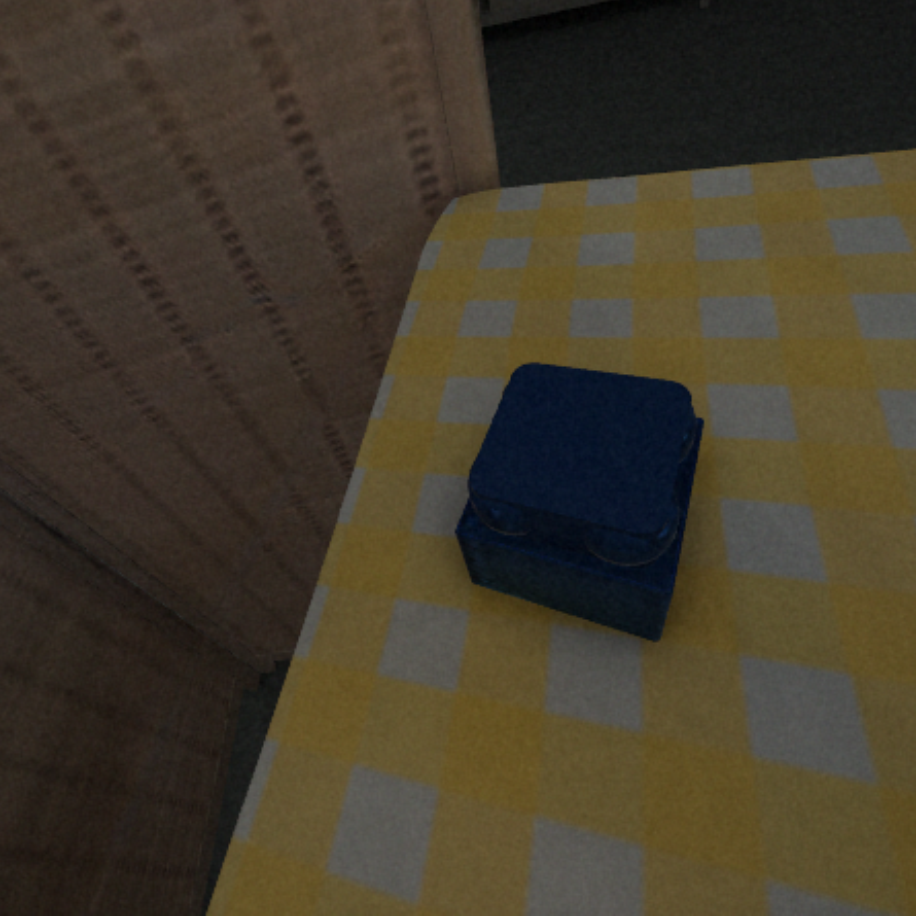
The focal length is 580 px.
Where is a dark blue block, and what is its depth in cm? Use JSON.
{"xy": [556, 517], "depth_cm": 16.0}
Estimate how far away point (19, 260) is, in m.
0.389
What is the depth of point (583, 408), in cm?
17.8
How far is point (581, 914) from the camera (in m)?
0.149
